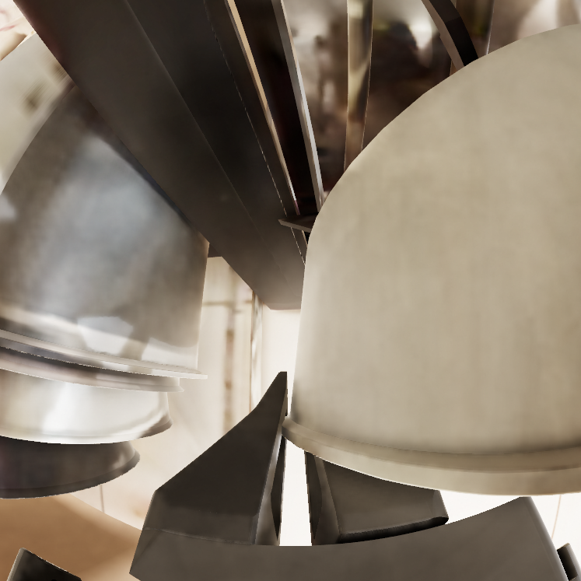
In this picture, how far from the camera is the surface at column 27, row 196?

7.6 cm.

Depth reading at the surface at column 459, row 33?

4.4 cm.

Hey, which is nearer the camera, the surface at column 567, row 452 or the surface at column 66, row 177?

The surface at column 567, row 452.

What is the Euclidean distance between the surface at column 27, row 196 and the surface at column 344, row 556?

14.5 cm.

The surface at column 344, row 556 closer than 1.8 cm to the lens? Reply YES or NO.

NO.

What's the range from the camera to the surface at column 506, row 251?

2.8 cm.

